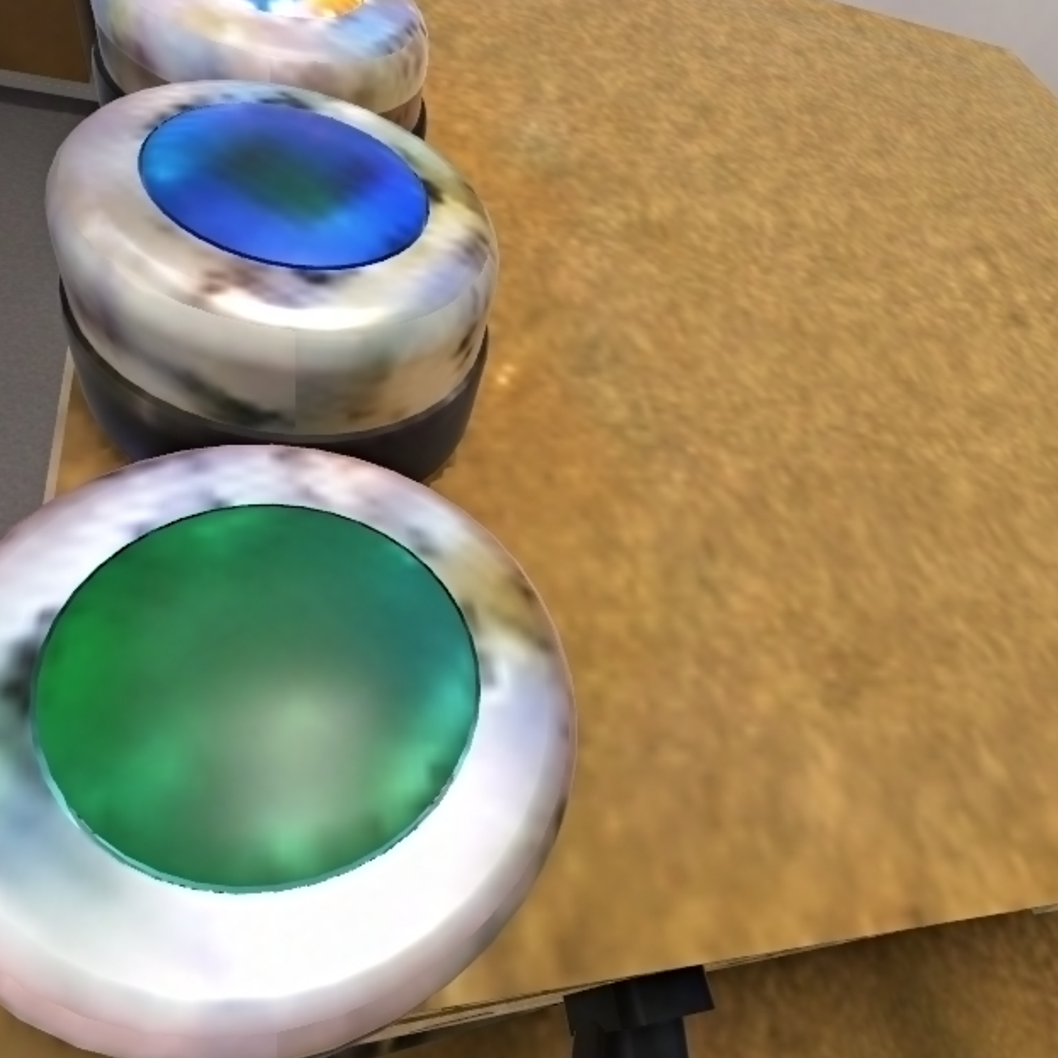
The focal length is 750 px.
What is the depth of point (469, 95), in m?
0.227
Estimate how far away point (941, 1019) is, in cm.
35.2
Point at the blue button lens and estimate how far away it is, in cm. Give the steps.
Pixel: (223, 167)
Edge pixels: (143, 158), (426, 215)
Size in the image = √((426 - 143)² + (215 - 158)²) = 289 px
Real size ≈ 4.2 cm
Depth = focal length · real size / size in the image = 750 · 4.2 / 289 = 10.9 cm
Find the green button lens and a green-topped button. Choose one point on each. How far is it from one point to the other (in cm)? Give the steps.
Green button lens: at (187, 714), depth ≈ 7.0 cm
Green-topped button: at (371, 933), depth ≈ 6.7 cm
Gap across the image ≈ 2.6 cm
Depth gap = 7.0 - 6.7 = 0.3 cm
Straight-line distance = √(gap across the image² + depth gap²) = √(2.6² + 0.3²) = 2.6 cm
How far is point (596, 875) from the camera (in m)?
0.113
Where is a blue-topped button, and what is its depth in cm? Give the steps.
Pixel: (420, 311)
Edge pixels: (56, 261), (495, 293)
Size in the image = √((495 - 56)² + (293 - 261)²) = 440 px
Real size ≈ 6.3 cm
Depth = focal length · real size / size in the image = 750 · 6.3 / 440 = 10.7 cm
